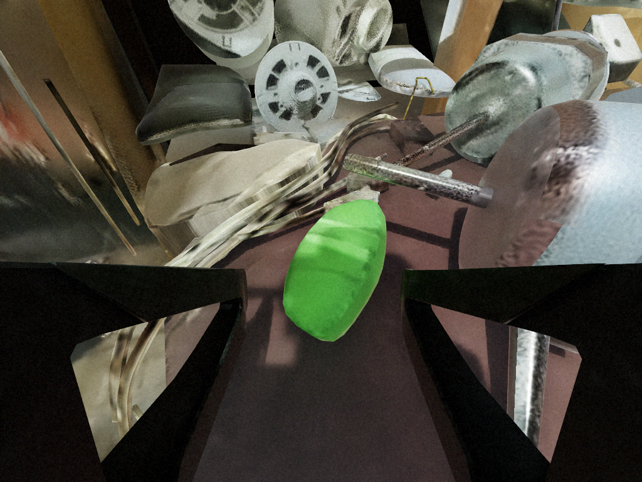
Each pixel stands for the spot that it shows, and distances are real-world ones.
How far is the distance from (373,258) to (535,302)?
6.9 centimetres

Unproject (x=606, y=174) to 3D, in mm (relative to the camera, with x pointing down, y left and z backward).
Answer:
(-17, -74, -62)

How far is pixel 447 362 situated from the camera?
62 millimetres

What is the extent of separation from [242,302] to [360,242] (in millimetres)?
55

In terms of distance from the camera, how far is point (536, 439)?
0.072m

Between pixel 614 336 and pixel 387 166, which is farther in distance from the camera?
pixel 387 166

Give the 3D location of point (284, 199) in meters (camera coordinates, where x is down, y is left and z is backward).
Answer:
(-0.026, 0.023, -0.152)

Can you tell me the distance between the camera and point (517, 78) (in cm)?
15.9

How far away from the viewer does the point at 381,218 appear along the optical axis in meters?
0.121

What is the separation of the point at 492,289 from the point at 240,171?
0.160 metres

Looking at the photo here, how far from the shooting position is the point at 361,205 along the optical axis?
126mm

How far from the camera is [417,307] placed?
0.076m

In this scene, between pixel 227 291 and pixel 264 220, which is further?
pixel 264 220

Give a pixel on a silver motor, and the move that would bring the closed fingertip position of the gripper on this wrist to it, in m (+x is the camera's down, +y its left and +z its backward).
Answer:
[573,57], offset (-0.134, -0.161, -0.068)

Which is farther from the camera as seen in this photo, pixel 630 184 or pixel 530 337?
pixel 530 337

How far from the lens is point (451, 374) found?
59 millimetres

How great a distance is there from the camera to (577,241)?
6.6cm
